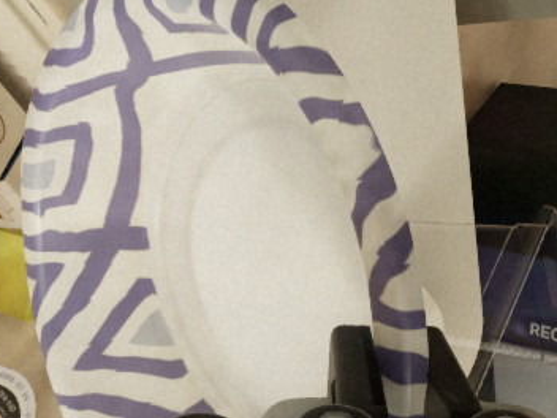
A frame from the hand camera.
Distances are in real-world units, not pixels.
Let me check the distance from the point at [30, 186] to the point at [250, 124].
approx. 6.8 cm
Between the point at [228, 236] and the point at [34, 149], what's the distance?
approx. 5.9 cm
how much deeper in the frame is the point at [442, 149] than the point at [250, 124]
approx. 46.0 cm
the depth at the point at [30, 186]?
approx. 24.1 cm
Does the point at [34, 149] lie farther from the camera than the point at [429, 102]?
no
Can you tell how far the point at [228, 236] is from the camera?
approx. 23.4 cm
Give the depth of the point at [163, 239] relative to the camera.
approx. 25.5 cm
